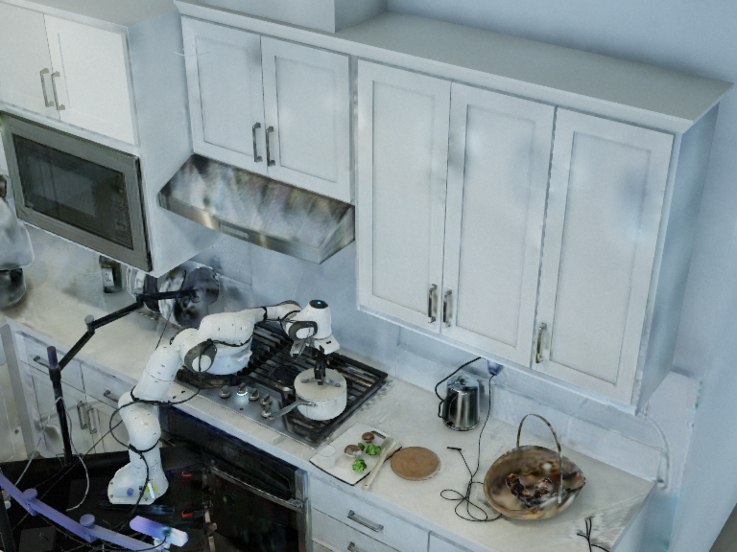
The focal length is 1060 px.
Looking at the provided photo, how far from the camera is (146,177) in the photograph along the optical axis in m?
3.953

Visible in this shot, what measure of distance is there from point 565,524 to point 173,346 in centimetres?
151.2

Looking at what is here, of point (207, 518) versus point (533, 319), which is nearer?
point (533, 319)

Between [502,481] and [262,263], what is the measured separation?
4.740 feet

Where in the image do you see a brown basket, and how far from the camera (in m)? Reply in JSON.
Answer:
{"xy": [497, 494], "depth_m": 3.824}

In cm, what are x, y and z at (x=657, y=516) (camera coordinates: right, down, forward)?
(107.9, 89.7, 397.2)

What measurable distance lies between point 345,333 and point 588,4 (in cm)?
181.8

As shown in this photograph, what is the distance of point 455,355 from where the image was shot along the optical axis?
4217 mm

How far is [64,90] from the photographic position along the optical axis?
13.022ft

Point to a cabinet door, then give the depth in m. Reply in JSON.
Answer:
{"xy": [521, 138], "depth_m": 3.226}

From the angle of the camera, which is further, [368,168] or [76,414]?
[76,414]

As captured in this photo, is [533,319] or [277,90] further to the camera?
[277,90]

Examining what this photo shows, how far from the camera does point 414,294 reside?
376.6 cm

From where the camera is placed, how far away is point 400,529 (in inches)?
151.98

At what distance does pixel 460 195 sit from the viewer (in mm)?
3447

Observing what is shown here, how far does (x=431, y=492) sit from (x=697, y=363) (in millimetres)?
1038

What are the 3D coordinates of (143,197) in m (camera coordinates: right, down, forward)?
(-0.846, -0.294, 4.001)

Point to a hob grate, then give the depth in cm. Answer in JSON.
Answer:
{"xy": [252, 368], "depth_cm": 444.2}

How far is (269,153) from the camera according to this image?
383.1 cm

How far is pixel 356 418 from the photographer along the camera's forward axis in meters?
4.206
